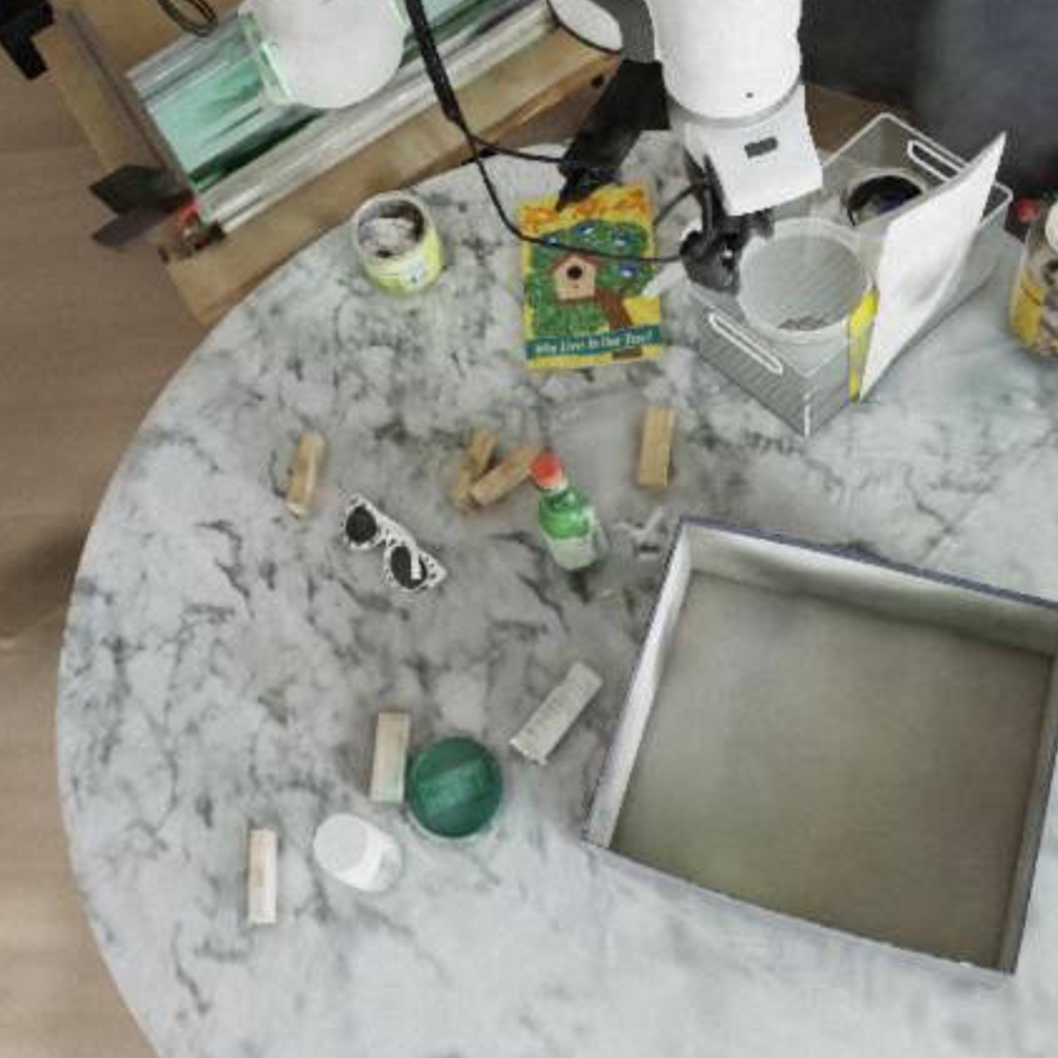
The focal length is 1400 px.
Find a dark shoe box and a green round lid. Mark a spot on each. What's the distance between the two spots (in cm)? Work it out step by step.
Dark shoe box: pixel (833, 793), depth ≈ 111.6 cm
Green round lid: pixel (457, 808), depth ≈ 117.9 cm
Gap in the image plane ≈ 30.2 cm
Depth gap = 117.9 - 111.6 = 6.3 cm
Straight-line distance = √(gap in the image plane² + depth gap²) = √(30.2² + 6.3²) = 30.9 cm
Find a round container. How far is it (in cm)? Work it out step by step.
Pixel: (424, 251)
Edges: (374, 195), (420, 288)
Apparent size = √((420 - 374)² + (288 - 195)²) = 104 px
Real size ≈ 10.4 cm
Distance = focal length · real size / apparent size = 1400 · 10.4 / 104 = 140.0 cm
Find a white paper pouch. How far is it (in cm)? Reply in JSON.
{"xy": [931, 239], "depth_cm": 109.8}
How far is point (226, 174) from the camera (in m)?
1.54
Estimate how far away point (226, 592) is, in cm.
132.3
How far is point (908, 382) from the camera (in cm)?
125.3
